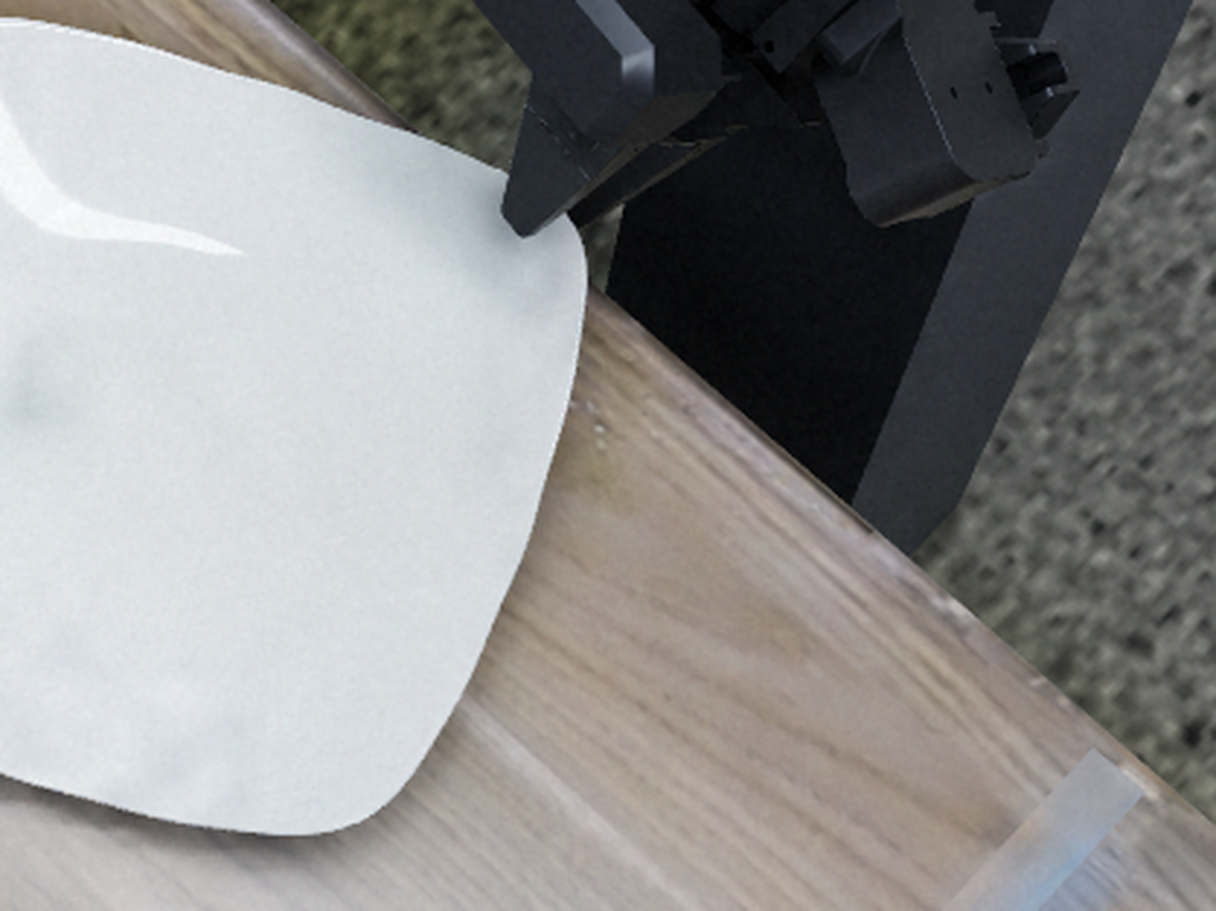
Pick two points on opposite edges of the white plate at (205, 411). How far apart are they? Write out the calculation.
Physical size ≈ 21.2 cm
Edges: (25, 782), (276, 84)
Size in pixels = sqrt((276 - 25)^2 + (782 - 84)^2) = 742 px
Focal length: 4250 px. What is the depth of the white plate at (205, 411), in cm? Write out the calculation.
Depth = focal length * physical size / size in pixels = 4250 * 21.2 / 742 = 121.4 cm
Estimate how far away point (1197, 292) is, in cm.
213.9
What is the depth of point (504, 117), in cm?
217.2
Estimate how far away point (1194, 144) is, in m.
2.17
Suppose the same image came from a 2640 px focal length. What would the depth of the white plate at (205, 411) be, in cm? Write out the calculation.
Depth = focal length * physical size / size in pixels = 2640 * 21.2 / 742 = 75.4 cm
